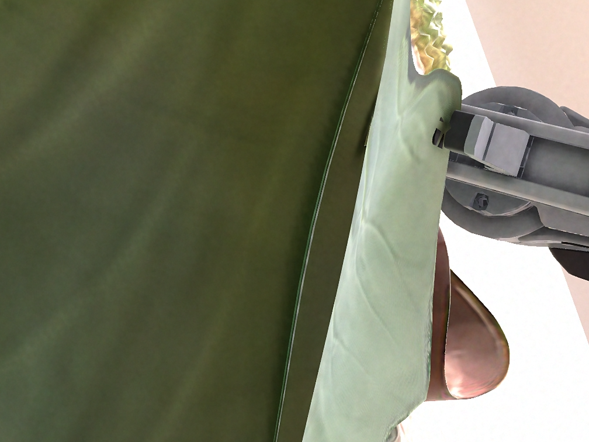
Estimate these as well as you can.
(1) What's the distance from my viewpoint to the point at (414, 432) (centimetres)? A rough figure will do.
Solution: 193 cm.
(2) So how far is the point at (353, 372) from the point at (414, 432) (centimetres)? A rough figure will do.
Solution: 165 cm.
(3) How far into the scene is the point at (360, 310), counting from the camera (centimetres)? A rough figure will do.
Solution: 36 cm.
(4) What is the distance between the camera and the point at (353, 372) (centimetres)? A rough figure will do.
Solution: 35 cm.
